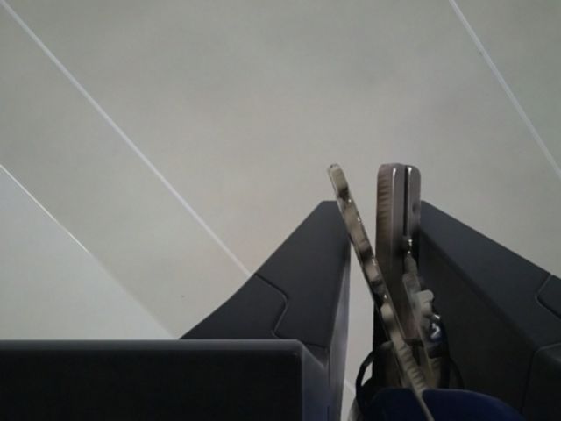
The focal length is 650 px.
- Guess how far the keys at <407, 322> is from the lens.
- 3 inches
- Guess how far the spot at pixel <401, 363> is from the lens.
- 3 inches
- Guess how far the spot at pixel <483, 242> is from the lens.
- 3 inches
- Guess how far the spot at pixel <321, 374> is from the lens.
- 2 inches
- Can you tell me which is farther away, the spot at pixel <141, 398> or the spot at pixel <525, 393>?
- The spot at pixel <525, 393>
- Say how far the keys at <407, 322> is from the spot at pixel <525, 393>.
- 1 inch
